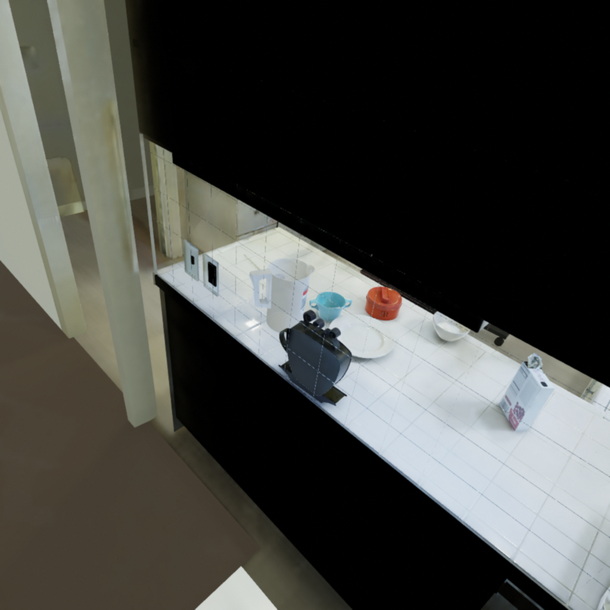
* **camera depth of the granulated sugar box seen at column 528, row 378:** 1.15 m
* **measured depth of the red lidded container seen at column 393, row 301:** 1.52 m
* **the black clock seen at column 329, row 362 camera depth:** 1.10 m
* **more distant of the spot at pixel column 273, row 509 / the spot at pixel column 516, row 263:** the spot at pixel column 273, row 509
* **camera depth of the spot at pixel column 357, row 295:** 1.63 m
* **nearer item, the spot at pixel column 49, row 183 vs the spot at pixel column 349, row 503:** the spot at pixel column 349, row 503
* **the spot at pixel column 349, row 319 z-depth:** 1.48 m
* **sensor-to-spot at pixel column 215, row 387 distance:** 1.68 m
